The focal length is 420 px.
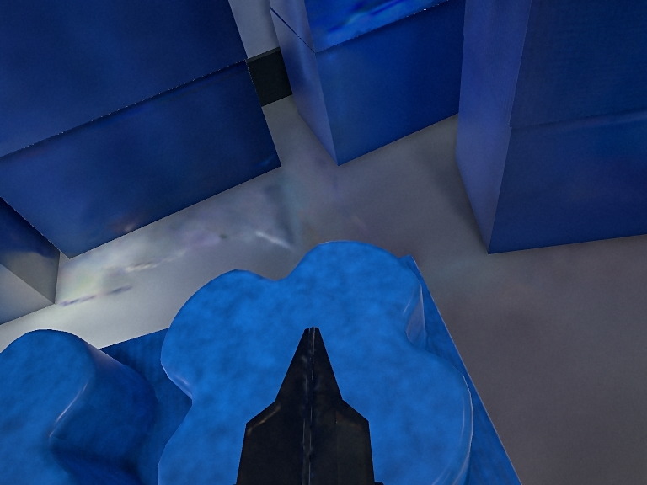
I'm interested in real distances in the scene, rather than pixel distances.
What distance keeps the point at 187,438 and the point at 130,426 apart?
66 mm

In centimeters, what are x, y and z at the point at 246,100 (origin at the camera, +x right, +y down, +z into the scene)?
(-8.9, -16.4, 48.7)

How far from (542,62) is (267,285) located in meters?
0.223

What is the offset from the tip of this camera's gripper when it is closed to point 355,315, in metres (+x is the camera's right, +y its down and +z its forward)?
(0.017, 0.007, 0.059)

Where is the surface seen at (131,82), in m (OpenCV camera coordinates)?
(-0.191, -0.159, 0.417)

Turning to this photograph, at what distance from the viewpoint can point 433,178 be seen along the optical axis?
0.504 meters

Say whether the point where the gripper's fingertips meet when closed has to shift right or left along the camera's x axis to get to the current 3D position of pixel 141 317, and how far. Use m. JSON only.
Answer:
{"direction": "left", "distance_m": 0.194}

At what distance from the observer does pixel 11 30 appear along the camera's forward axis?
1.157 ft

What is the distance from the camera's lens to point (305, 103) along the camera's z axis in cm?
56.7

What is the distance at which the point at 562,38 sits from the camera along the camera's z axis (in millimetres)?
254

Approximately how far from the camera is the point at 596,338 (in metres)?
0.354

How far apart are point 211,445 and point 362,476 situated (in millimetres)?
100

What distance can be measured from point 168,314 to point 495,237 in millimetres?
345

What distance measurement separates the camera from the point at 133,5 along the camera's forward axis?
37.5 centimetres

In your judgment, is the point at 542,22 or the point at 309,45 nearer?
the point at 542,22

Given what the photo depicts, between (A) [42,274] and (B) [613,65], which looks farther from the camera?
(A) [42,274]

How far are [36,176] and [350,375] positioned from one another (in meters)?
0.445

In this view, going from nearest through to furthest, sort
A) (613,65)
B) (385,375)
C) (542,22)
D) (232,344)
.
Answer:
(385,375)
(232,344)
(542,22)
(613,65)

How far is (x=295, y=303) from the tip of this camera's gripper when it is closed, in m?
0.068

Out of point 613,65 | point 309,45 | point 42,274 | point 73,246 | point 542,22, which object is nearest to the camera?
point 542,22

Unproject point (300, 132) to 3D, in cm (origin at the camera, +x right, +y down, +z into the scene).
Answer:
(-3.4, -16.0, 61.1)

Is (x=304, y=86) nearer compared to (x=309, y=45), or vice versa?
(x=309, y=45)

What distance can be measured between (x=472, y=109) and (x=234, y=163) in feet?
0.952

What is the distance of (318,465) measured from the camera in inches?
2.93

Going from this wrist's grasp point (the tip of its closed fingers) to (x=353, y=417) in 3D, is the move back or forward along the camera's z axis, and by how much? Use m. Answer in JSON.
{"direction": "back", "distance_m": 0.035}

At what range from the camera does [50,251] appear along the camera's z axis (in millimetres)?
524

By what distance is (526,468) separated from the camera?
306mm
